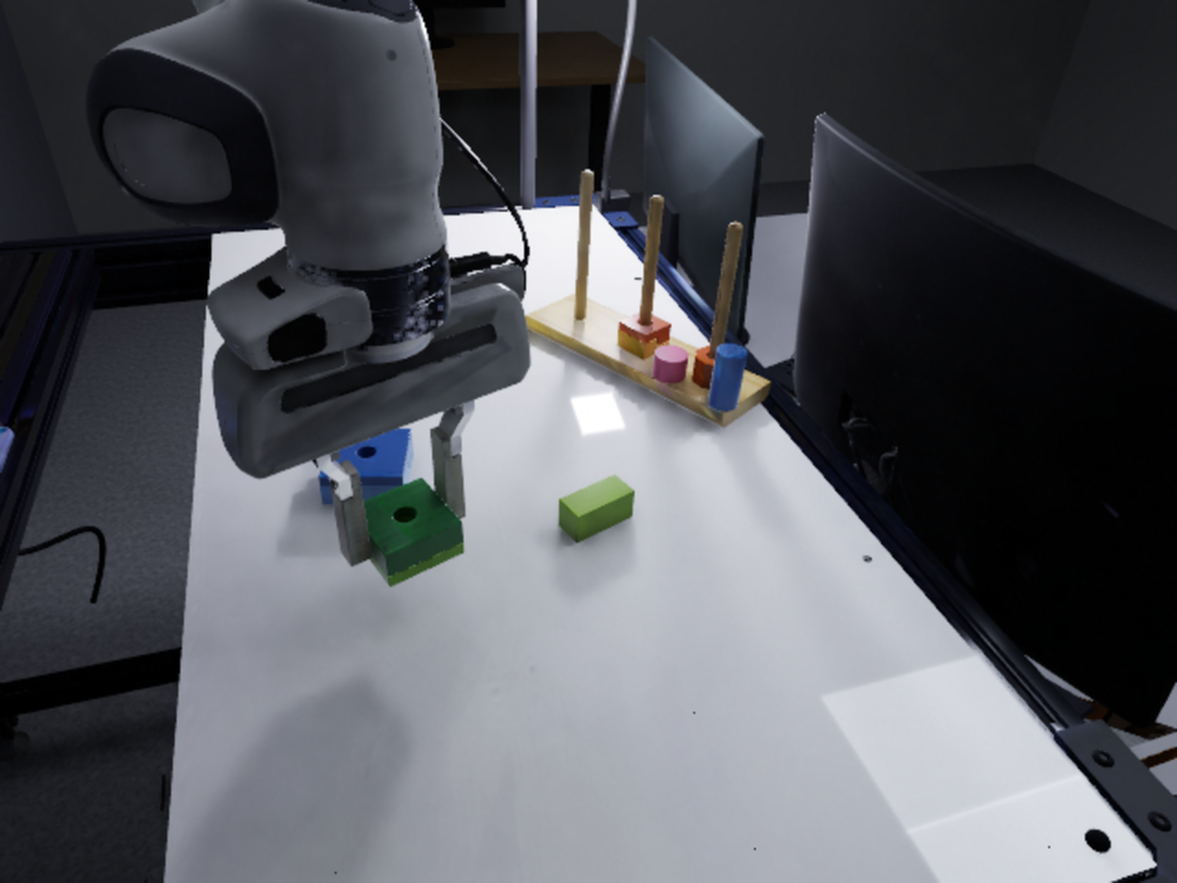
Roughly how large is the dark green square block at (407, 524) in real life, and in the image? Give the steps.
Real size ≈ 6.1 cm
Endpoints: (369, 542), (448, 506)
Apparent size = √((448 - 369)² + (542 - 506)²) = 87 px
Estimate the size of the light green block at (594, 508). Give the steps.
Real size ≈ 7.0 cm
Endpoints: (558, 526), (634, 489)
Apparent size = √((634 - 558)² + (526 - 489)²) = 85 px
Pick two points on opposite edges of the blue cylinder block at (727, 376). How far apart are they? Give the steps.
Real size ≈ 6.6 cm
Endpoints: (721, 411), (733, 344)
Apparent size = √((733 - 721)² + (411 - 344)²) = 68 px
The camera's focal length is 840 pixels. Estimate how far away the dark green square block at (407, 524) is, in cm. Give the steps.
Depth = focal length × real size / apparent size = 840 × 6.1 / 87 = 58.9 cm
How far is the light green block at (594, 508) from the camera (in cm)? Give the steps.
Depth = focal length × real size / apparent size = 840 × 7.0 / 85 = 69.2 cm
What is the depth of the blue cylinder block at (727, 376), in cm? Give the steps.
Depth = focal length × real size / apparent size = 840 × 6.6 / 68 = 81.5 cm
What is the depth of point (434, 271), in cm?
46.5
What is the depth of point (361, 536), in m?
0.574
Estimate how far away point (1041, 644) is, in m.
0.773
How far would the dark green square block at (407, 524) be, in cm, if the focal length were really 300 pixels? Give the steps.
Depth = focal length × real size / apparent size = 300 × 6.1 / 87 = 21.0 cm
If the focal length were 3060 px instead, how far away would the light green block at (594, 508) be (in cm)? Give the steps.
Depth = focal length × real size / apparent size = 3060 × 7.0 / 85 = 252.0 cm
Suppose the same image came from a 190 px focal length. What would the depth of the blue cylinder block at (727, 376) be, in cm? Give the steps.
Depth = focal length × real size / apparent size = 190 × 6.6 / 68 = 18.4 cm
